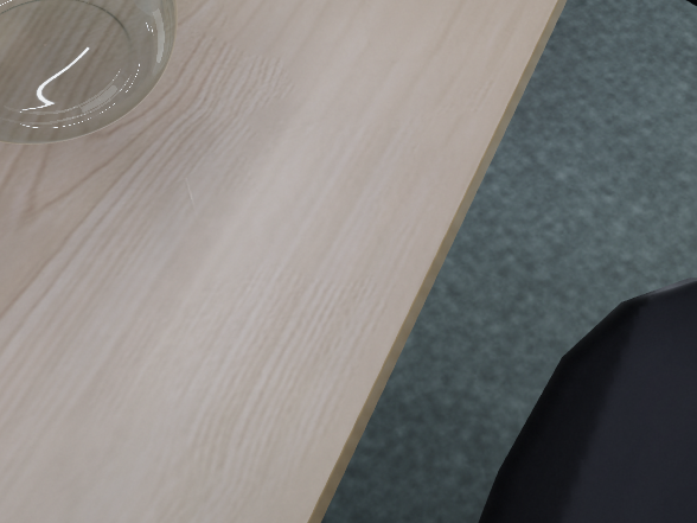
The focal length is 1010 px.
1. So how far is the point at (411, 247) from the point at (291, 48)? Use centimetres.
around 7.7cm
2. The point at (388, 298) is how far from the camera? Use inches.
around 10.0in
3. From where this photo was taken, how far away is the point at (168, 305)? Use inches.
around 9.9in
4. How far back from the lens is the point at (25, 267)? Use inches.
around 10.1in
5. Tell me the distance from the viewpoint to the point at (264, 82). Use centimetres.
around 29.1cm
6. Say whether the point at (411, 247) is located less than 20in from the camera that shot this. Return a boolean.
true
